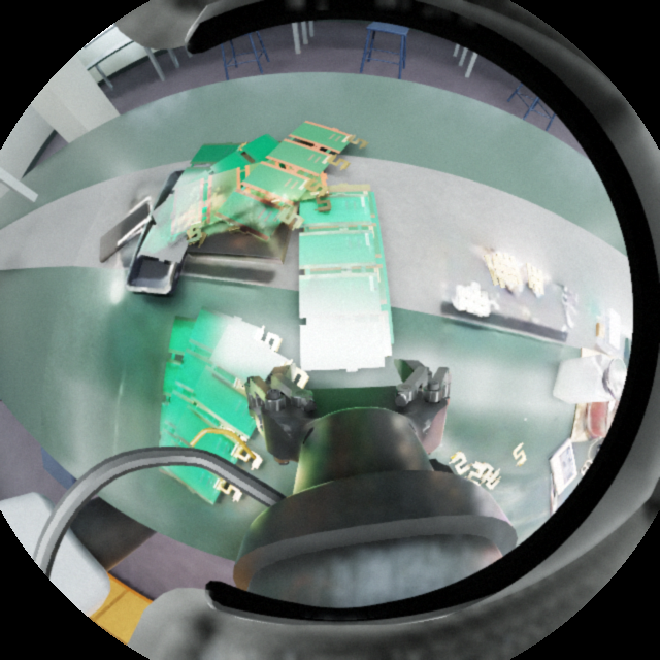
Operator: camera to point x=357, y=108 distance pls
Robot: 32.2 cm
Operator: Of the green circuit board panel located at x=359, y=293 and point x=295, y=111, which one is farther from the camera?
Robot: point x=295, y=111
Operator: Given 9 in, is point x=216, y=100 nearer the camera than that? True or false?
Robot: false
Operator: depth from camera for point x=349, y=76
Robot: 34.5 cm
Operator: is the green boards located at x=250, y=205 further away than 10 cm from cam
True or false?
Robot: true
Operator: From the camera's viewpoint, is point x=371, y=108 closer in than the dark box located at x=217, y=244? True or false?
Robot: false
